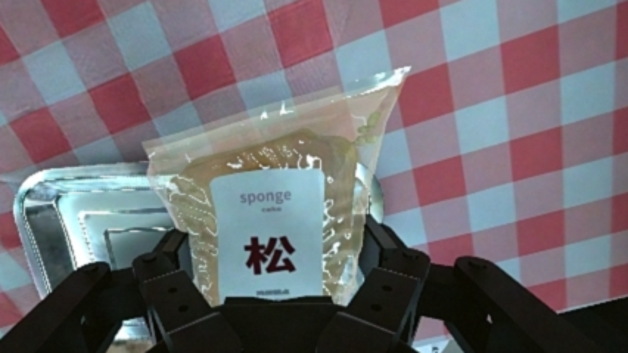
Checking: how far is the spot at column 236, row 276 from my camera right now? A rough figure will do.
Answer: 5 in.
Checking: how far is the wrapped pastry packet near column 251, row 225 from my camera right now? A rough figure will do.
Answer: 5 in.
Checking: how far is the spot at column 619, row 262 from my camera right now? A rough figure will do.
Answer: 11 in.
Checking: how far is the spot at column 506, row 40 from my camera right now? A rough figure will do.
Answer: 8 in.
